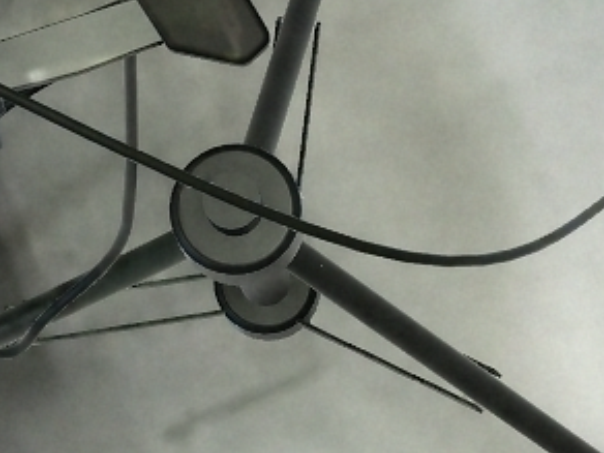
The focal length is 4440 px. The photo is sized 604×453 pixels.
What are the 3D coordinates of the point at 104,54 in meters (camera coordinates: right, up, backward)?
(-0.077, 0.067, -1.726)

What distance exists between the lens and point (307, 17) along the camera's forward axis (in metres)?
2.24

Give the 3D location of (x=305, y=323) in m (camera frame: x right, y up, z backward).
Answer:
(0.002, -0.050, -2.270)

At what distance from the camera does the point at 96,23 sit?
1.73 metres

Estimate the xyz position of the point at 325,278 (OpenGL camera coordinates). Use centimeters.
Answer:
(1.1, -2.4, -207.8)

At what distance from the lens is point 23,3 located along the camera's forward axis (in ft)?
5.70

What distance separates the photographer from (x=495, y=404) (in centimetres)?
221.9

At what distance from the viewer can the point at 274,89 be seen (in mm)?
2145

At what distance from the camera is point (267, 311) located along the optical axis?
2272mm

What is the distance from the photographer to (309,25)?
2.24 m

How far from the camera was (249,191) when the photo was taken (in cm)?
197.7

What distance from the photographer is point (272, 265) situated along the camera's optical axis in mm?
2008
